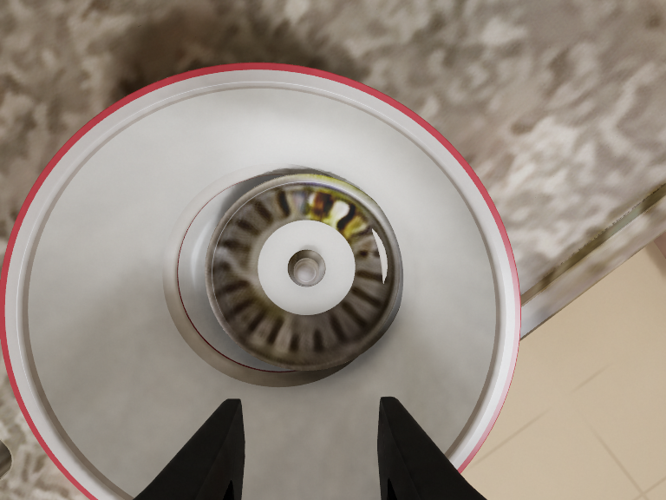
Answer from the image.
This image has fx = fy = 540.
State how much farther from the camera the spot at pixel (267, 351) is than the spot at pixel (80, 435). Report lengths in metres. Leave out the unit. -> 0.06
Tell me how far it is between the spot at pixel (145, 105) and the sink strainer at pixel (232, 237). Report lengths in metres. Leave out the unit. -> 0.09
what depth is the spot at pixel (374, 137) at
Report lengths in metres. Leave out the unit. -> 0.17
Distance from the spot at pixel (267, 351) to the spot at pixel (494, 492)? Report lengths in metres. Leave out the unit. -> 1.11
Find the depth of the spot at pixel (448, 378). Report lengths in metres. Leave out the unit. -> 0.19
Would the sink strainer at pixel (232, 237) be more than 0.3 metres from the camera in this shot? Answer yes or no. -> no
